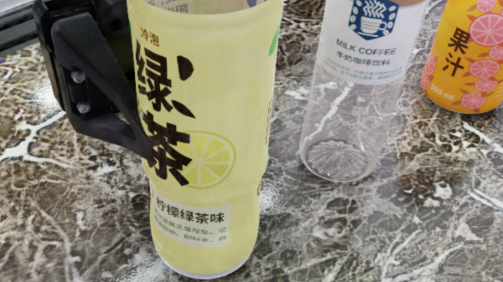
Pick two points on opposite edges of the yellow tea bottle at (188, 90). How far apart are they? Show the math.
True span ≈ 5.8 cm
Endpoints: (136, 90), (273, 90)
Span in pixels = 273 − 136 = 137 px
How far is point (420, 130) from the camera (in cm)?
41.9
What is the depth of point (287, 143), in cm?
41.0
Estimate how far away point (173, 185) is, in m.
0.27
